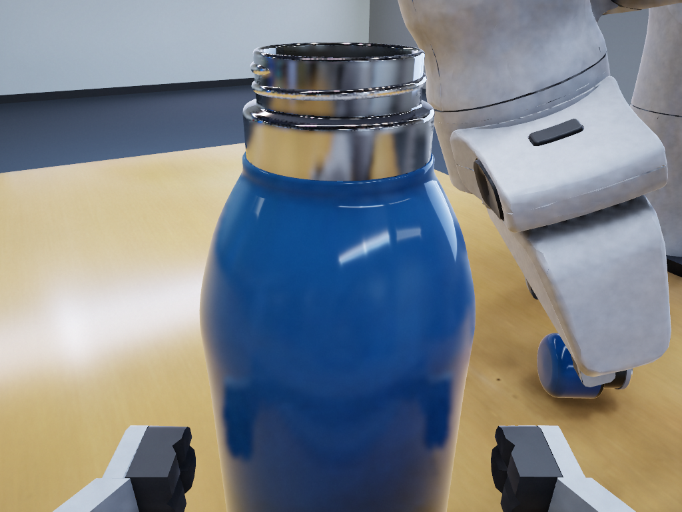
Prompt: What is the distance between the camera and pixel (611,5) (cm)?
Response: 25cm

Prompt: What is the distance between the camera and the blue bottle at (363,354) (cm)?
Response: 10cm

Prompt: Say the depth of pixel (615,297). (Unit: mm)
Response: 209mm

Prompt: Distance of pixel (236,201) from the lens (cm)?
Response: 11cm

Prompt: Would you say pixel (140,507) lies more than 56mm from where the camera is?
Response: yes

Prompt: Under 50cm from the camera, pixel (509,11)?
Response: yes

